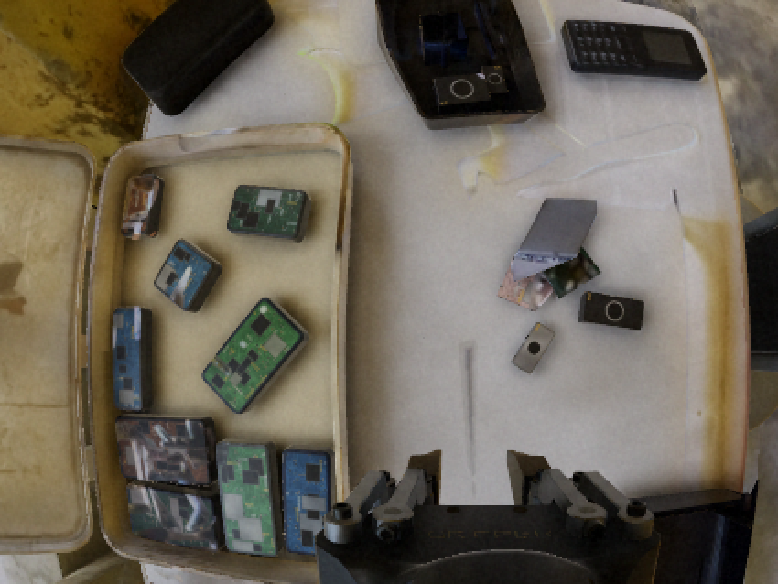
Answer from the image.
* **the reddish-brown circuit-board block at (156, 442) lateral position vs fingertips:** 21.7 centimeters left.
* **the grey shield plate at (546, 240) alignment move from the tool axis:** 5.0 centimeters right, then 11.6 centimeters up.
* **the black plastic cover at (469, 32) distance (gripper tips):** 29.7 centimeters.
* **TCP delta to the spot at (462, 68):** 0.5 centimeters left, then 24.7 centimeters up, then 8.6 centimeters forward.
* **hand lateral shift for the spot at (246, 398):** 14.3 centimeters left.
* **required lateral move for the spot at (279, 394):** Left.
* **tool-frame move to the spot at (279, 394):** 12.6 centimeters left, then 1.6 centimeters up, then 6.5 centimeters forward.
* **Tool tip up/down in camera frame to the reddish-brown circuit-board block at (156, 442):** Down.
